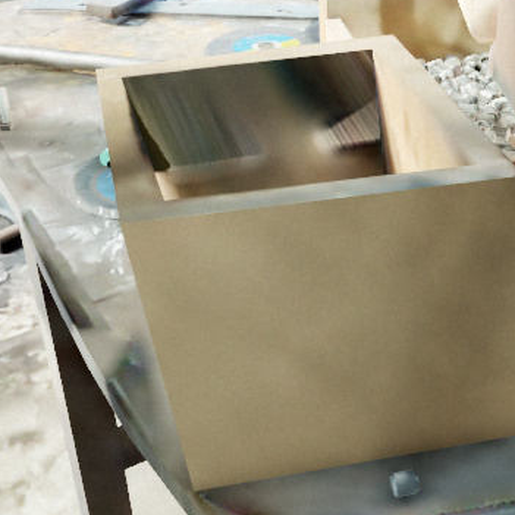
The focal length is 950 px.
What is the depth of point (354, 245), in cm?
34.2
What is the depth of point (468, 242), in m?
0.353
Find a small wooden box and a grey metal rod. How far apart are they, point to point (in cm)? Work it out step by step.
Small wooden box: pixel (319, 283), depth ≈ 34.7 cm
Grey metal rod: pixel (52, 59), depth ≈ 76.3 cm
Difference across the image ≈ 27.1 cm
Depth difference = 76.3 - 34.7 = 41.6 cm
Straight-line distance = √(difference across the image² + depth difference²) = √(27.1² + 41.6²) = 49.6 cm
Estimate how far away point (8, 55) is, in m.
0.773
